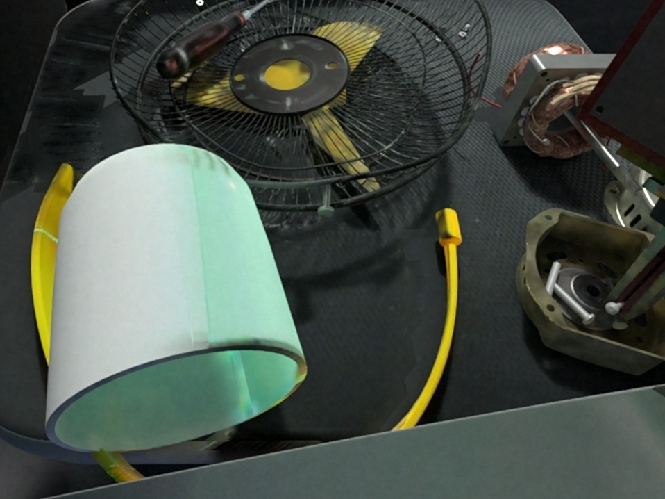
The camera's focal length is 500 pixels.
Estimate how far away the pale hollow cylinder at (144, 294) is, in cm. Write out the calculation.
Physical span: about 15.2 cm
Opposite edges: (103, 161), (189, 440)
Span in pixels = sqrt((189 - 103)^2 + (440 - 161)^2) = 292 px
Depth = focal length * physical span / span in pixels = 500 * 15.2 / 292 = 26.0 cm
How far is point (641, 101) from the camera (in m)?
0.267
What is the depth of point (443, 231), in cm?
32.8
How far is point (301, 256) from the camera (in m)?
0.337
